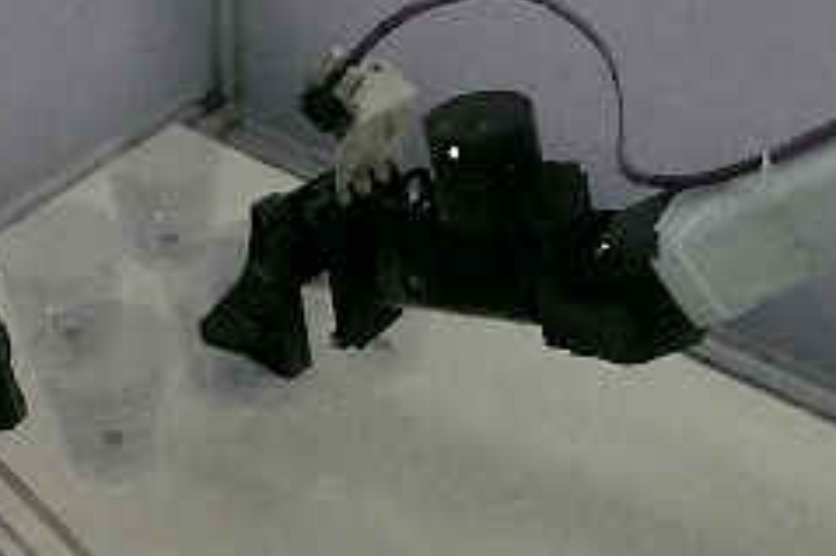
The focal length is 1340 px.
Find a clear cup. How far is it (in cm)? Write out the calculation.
Location: (78, 365)
Edges: (103, 301), (103, 482)
Apparent size = 482 − 301 = 181 px
Actual size ≈ 11.3 cm
Distance from the camera = focal length × actual size / apparent size = 1340 × 11.3 / 181 = 83.7 cm
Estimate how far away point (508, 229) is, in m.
0.681
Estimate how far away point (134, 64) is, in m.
1.159
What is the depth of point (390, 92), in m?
0.732
